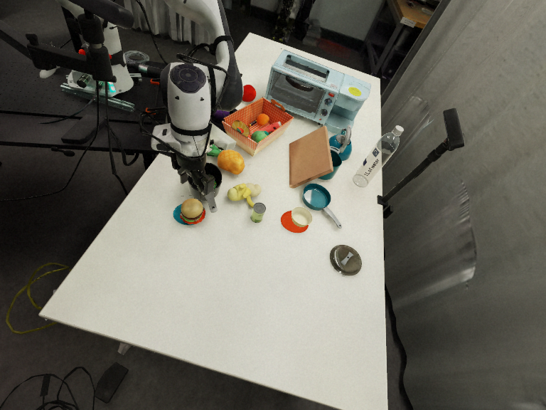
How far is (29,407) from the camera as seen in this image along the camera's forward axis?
109.6 centimetres

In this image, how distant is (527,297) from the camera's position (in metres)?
0.92

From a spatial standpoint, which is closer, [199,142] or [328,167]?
[199,142]

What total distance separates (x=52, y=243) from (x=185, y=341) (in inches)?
50.23

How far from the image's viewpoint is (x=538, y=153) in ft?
3.32

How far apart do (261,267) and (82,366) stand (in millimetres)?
1036

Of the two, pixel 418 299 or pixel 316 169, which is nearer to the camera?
pixel 316 169

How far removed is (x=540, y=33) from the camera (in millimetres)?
1095

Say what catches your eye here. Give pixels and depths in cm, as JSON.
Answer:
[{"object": "teal pan", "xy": [312, 195], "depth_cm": 106.1}, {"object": "toy burger", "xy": [190, 211], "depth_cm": 82.9}, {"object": "red checkered basket", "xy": [261, 107], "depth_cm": 121.9}, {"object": "clear water bottle", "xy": [371, 167], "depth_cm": 105.2}, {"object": "brown panel", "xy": [303, 159], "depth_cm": 108.8}, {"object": "light blue toaster oven", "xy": [341, 88], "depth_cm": 117.8}]

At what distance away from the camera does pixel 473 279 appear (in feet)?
3.78

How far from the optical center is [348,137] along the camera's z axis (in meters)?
1.14

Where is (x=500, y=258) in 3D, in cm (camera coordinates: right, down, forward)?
(90.1, 21.3, 106.1)

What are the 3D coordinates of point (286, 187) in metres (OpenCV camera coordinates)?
(0.055, -0.069, 1.059)

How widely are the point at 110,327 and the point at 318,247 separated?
64.2cm

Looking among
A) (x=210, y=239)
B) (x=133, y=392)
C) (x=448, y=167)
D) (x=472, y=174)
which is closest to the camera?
(x=210, y=239)

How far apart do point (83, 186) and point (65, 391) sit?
3.665ft

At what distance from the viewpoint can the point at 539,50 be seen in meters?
1.10

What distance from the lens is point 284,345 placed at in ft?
2.40
